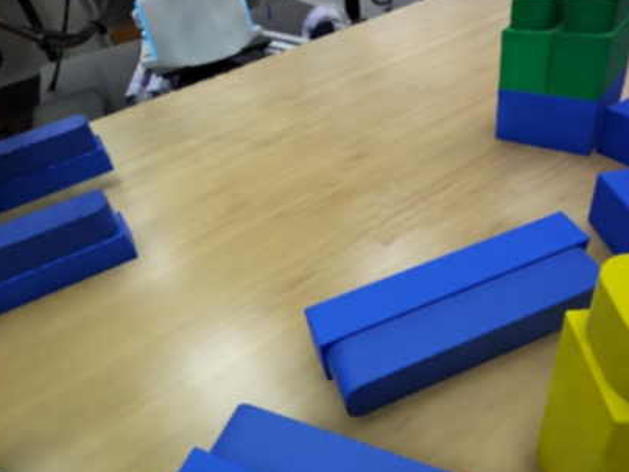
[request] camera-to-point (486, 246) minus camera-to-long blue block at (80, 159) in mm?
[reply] -153 mm
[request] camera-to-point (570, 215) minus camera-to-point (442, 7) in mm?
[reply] -352 mm
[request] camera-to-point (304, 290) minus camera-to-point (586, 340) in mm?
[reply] 141 mm
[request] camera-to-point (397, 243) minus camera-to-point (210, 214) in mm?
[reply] -59 mm
